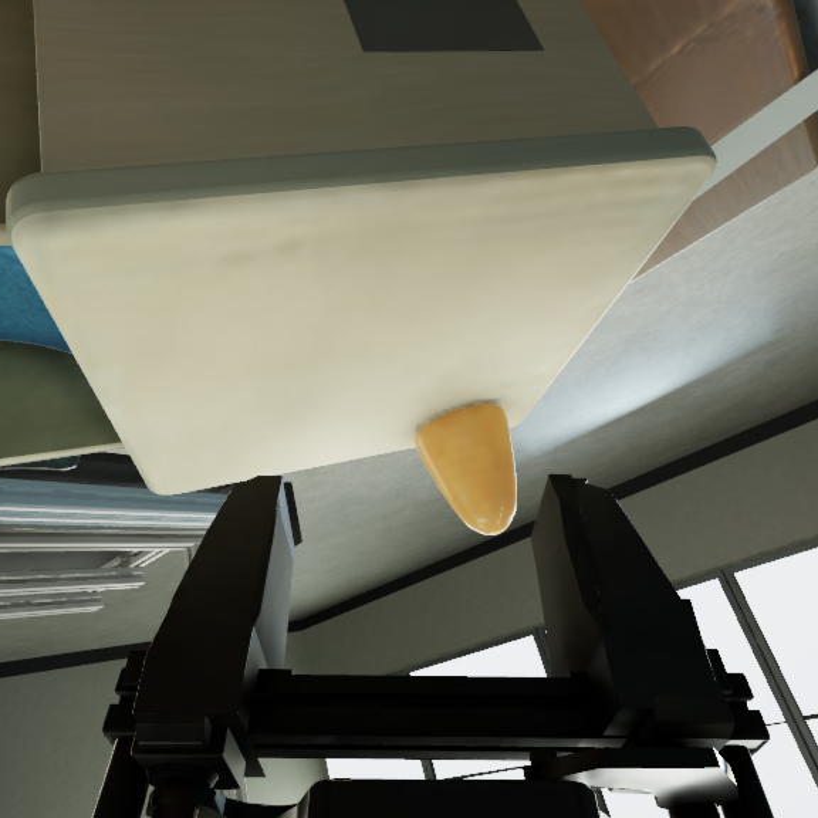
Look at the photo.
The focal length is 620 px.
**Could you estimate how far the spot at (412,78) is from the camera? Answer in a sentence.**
From the viewpoint of this photo, the spot at (412,78) is 5.5 inches away.

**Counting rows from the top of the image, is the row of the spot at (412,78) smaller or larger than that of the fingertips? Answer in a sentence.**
The row number is smaller for the spot at (412,78).

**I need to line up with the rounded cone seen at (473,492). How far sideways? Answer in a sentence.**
Lining my fingers up with the rounded cone seen at (473,492) takes a sideways move of 0.9 inches to the right.

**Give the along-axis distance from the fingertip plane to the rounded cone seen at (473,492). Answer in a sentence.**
Ignoring sideways offset, the rounded cone seen at (473,492) is ahead of the fingertips along the approach axis by 2.3 inches.

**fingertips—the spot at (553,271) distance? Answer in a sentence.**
The spot at (553,271) sits 2.9 inches from the gripper's fingertips.

